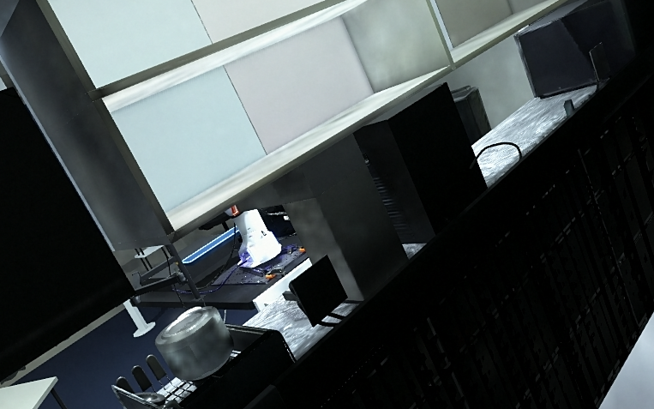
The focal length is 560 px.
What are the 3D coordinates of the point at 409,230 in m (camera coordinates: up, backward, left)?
(-0.083, -1.798, -0.262)

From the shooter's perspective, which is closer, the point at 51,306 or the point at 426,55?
the point at 51,306

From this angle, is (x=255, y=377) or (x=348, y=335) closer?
(x=255, y=377)

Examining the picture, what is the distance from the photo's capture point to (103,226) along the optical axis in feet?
4.053

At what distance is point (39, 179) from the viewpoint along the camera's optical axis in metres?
0.890

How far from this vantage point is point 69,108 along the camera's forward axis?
41.08 inches

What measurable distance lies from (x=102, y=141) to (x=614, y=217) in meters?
1.893

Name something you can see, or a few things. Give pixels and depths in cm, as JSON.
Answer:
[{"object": "cabinet", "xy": [384, 38], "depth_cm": 171.1}, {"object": "steel pot", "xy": [206, 336], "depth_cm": 126.4}]

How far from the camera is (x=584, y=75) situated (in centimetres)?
270.3

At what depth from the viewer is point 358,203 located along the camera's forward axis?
155.7 centimetres

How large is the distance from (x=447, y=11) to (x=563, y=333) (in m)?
1.221

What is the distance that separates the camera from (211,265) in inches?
114.22

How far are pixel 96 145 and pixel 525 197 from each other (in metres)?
1.283

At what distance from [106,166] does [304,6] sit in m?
0.895

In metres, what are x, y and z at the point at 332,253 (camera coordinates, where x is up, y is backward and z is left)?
(-0.134, -1.532, -0.013)

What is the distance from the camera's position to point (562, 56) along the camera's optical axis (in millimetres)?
2727

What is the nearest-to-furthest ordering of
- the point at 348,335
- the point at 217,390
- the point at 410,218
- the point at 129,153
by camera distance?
the point at 129,153 < the point at 217,390 < the point at 348,335 < the point at 410,218

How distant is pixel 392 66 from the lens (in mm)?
1741
